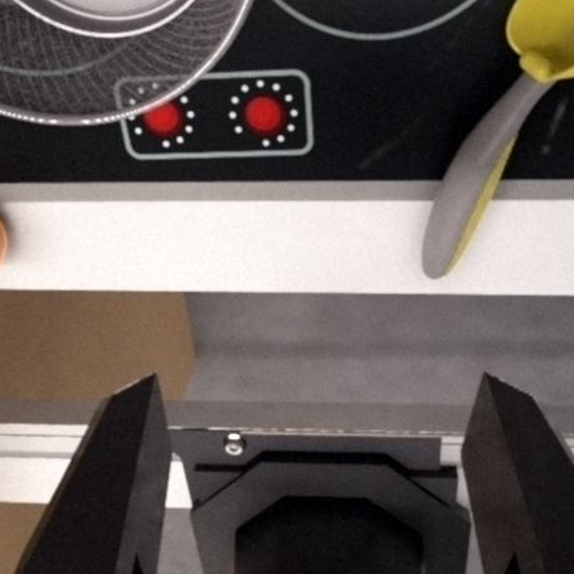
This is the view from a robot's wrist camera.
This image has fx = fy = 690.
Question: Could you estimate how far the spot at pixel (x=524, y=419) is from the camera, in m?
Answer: 0.110

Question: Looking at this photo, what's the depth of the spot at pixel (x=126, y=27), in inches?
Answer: 9.5

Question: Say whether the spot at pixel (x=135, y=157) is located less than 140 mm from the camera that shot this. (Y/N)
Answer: N

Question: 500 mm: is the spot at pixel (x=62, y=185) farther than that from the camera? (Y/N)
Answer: N

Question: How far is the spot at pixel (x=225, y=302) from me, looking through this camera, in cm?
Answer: 97.6

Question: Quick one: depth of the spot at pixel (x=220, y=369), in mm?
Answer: 1051

